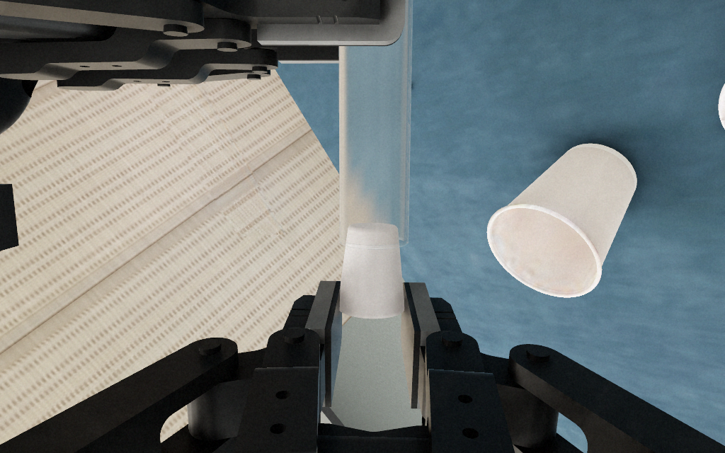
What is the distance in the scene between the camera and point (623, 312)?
419 millimetres

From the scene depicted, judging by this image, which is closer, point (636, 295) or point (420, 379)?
point (420, 379)

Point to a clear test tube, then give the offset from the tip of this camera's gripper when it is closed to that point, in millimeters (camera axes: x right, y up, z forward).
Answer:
[374,80], offset (0, 68, -21)

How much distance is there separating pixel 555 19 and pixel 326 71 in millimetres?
234

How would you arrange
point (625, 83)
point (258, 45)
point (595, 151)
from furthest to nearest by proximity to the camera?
point (595, 151) → point (625, 83) → point (258, 45)

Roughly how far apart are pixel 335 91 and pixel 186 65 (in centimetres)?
34.5

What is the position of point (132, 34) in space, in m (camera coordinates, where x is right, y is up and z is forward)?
(-0.056, 0.047, 0.121)

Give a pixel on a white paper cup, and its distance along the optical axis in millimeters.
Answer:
(535, 234), 355 millimeters

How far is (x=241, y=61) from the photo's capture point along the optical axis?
155 millimetres

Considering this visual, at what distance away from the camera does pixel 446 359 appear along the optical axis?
4.21 inches

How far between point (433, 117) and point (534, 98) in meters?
0.097

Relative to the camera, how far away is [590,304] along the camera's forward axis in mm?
439

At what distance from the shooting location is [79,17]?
0.326 ft

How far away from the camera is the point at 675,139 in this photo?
301mm

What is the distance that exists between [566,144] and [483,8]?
4.39 inches

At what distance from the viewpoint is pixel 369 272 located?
0.469ft

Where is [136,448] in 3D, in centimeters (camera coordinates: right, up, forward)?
(-4.0, -4.0, 8.8)

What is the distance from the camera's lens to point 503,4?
0.318 meters

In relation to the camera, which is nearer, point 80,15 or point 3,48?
point 80,15
